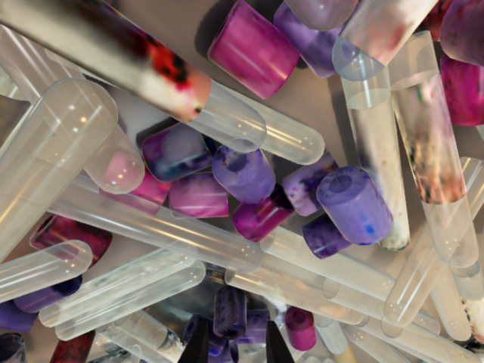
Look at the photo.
The gripper is lined up with the spot at (470, 154) once it moves 0.084 m right and 0.075 m up.
Aligning the fingers with the spot at (6, 352), as seen in the wrist camera, takes a vertical move of 0.026 m down.
To reach the spot at (6, 352), the hand has to go left.
To aim directly at the spot at (79, 340), the end effector must shift, in its own camera frame, down.
The lateral correction needed for the spot at (79, 340) is to the left.
